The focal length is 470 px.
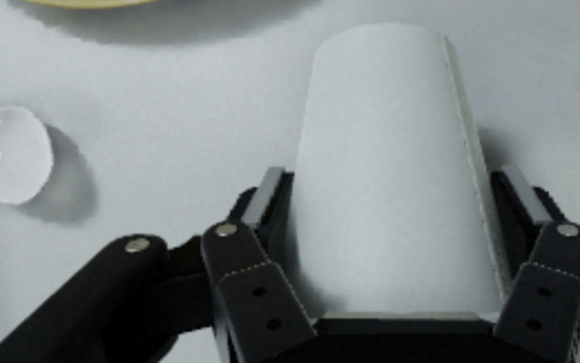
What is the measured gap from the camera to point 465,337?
0.237 feet

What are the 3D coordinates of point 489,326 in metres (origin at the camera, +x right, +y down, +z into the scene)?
(0.038, 0.026, 0.087)

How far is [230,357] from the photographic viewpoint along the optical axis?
0.331 feet

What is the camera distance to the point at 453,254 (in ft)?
0.38

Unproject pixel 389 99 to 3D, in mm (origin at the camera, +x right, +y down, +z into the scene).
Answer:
(30, -25, 130)

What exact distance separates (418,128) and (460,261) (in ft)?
0.12

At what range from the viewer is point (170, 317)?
11.9 centimetres

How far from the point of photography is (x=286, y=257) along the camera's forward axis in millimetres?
138

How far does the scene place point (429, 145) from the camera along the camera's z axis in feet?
0.41

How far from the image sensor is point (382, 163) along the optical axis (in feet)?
0.41

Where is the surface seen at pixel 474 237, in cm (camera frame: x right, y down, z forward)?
(4.9, 1.4, 11.9)

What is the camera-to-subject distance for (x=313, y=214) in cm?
13.1

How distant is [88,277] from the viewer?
0.11 metres
